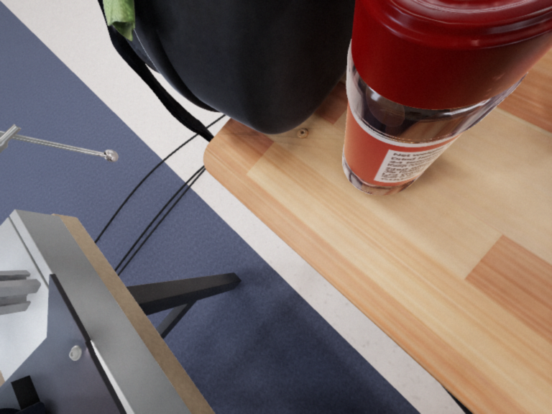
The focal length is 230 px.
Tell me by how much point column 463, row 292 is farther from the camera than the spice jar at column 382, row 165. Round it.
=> About 2 cm
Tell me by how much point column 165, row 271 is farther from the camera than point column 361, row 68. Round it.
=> About 69 cm
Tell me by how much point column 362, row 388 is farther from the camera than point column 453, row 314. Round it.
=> About 44 cm
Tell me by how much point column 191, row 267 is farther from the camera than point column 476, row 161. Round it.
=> About 60 cm
